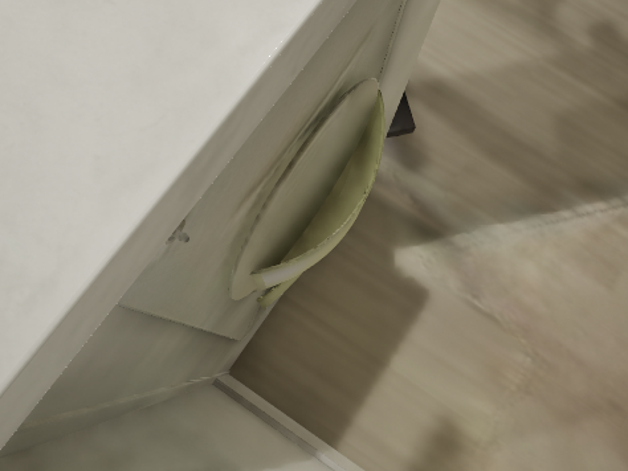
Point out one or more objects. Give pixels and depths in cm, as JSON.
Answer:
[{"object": "round disc", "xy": [268, 234], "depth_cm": 48.7}]

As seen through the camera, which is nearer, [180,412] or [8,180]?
[8,180]

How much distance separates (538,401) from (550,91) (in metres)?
0.788

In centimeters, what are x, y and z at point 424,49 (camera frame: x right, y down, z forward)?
(29.3, -49.1, 130.1)

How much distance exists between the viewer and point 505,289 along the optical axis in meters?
1.158

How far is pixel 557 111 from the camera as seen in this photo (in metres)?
1.271

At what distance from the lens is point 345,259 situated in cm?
116.3

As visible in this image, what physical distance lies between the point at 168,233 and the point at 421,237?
39.37 inches

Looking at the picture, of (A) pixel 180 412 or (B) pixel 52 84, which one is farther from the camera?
(A) pixel 180 412

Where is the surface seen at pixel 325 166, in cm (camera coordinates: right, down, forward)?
(1.3, -7.5, 53.4)

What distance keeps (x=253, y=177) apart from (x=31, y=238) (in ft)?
0.651

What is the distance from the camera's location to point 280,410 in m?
1.077

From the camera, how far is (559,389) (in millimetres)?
1107

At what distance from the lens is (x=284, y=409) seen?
1.081 metres

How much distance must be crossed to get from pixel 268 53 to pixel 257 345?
954mm

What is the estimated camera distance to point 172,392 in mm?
618

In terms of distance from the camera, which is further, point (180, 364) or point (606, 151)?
point (606, 151)

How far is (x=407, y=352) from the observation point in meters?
1.117
